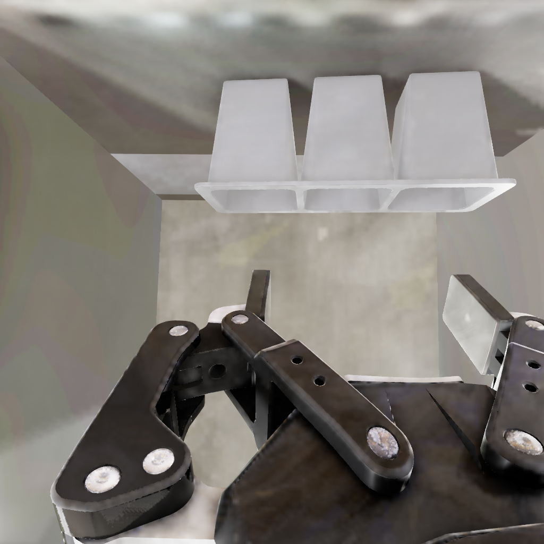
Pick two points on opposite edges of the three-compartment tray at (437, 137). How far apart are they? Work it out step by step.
Physical size: about 12.1 cm
Opposite edges: (212, 151), (491, 140)
Size in pixels = sqrt((491 - 212)^2 + (151 - 140)^2) = 279 px
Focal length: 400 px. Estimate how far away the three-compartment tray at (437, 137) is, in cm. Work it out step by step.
Distance = focal length * physical size / size in pixels = 400 * 12.1 / 279 = 17.3 cm
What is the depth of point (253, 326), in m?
0.11
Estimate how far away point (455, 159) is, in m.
0.17
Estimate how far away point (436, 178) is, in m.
0.17
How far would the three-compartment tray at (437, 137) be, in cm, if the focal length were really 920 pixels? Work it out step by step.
Distance = focal length * physical size / size in pixels = 920 * 12.1 / 279 = 39.9 cm
